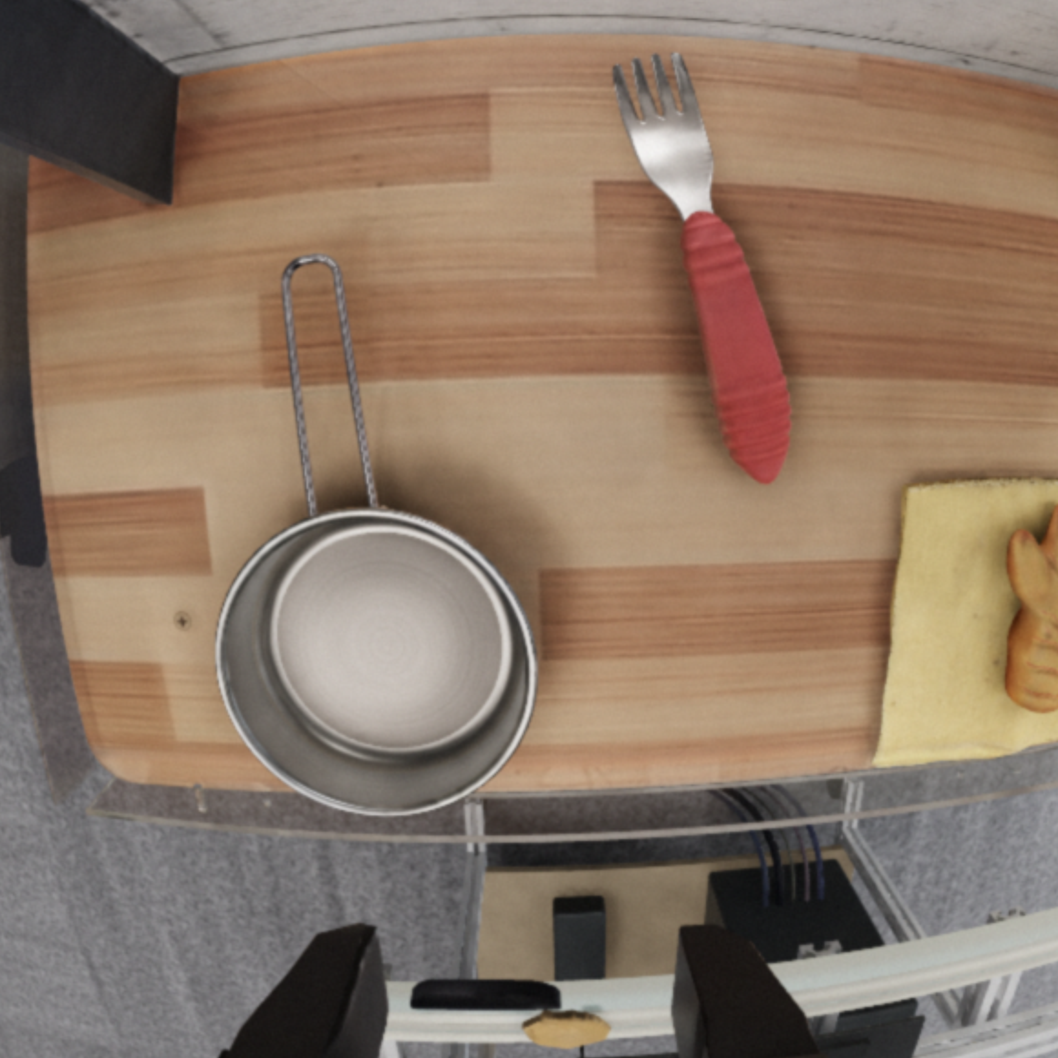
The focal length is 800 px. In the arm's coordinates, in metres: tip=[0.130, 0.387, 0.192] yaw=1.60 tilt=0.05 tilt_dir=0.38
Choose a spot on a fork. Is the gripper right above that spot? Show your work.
Fork: at (739, 363)
Going straight down, the gripper lands at: (535, 699)
Gap right in the picture ≈ 0.059 m
Gap up in the picture ≈ 0.109 m
Picture right, in the arm's axes = (cos(yaw), sin(yaw)) = (cos(1.60), sin(1.60)) = (-0.029, 1.000)
Picture up, in the arm's axes = (-sin(yaw), cos(yaw)) = (-1.000, -0.029)
Move = gap right · picture right + gap up · picture up = 0.059 · (-0.029, 1.000) + 0.109 · (-1.000, -0.029) = (-0.111, 0.056) m
Goal = tip + move = (0.130, 0.387) + (-0.111, 0.056) = (0.019, 0.443) m
Distance to move = √((-0.111)² + 0.056²) = 0.124 m
Lined up (within 0.02 m)? 0.124 ≥ 0.02, so no
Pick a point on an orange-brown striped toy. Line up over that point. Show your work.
Orange-brown striped toy: at (1051, 639)
Going straight down, the gripper lands at: (535, 699)
Gap right in the picture ≈ 0.174 m
Gap up in the picture ≈ 0.025 m
Picture right, in the arm's axes = (cos(yaw), sin(yaw)) = (cos(1.60), sin(1.60)) = (-0.029, 1.000)
Picture up, in the arm's axes = (-sin(yaw), cos(yaw)) = (-1.000, -0.029)
Move = gap right · picture right + gap up · picture up = 0.174 · (-0.029, 1.000) + 0.025 · (-1.000, -0.029) = (-0.030, 0.173) m
Goal = tip + move = (0.130, 0.387) + (-0.030, 0.173) = (0.100, 0.560) m
Distance to move = √((-0.030)² + 0.173²) = 0.176 m
Already lined up (within 0.02 m)? 0.176 ≥ 0.02, so no
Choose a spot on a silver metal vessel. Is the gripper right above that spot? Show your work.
Silver metal vessel: at (427, 712)
Going straight down, the gripper lands at: (535, 699)
Gap right in the picture ≈ -0.036 m
Gap up in the picture ≈ -0.004 m
Picture right, in the arm's axes = (cos(yaw), sin(yaw)) = (cos(1.60), sin(1.60)) = (-0.029, 1.000)
Picture up, in the arm's axes = (-sin(yaw), cos(yaw)) = (-1.000, -0.029)
Move = gap right · picture right + gap up · picture up = -0.036 · (-0.029, 1.000) + (-0.004) · (-1.000, -0.029) = (0.005, -0.036) m
Goal = tip + move = (0.130, 0.387) + (0.005, -0.036) = (0.135, 0.351) m
Distance to move = √(0.005² + (-0.036)²) = 0.036 m
Lined up (within 0.02 m)? 0.036 ≥ 0.02, so no
